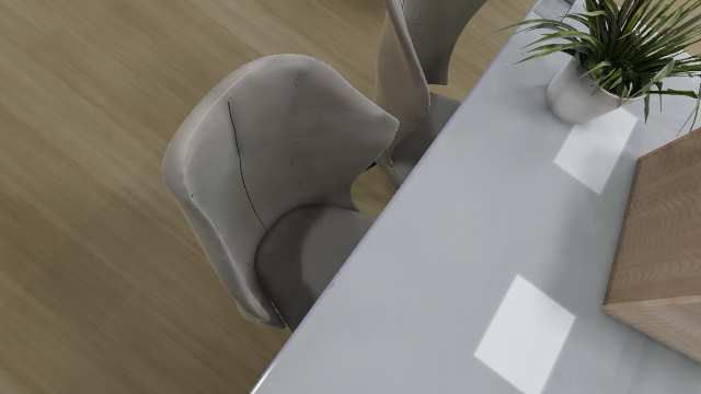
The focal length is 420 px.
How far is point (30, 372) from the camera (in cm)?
120.0
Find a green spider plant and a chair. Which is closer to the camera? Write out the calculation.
Green spider plant: at (607, 58), depth ≈ 79.9 cm
Chair: at (232, 159), depth ≈ 66.7 cm
Compare the depths: 66.7 < 79.9
Closer: chair
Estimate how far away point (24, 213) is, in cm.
133.1
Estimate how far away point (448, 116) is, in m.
1.171
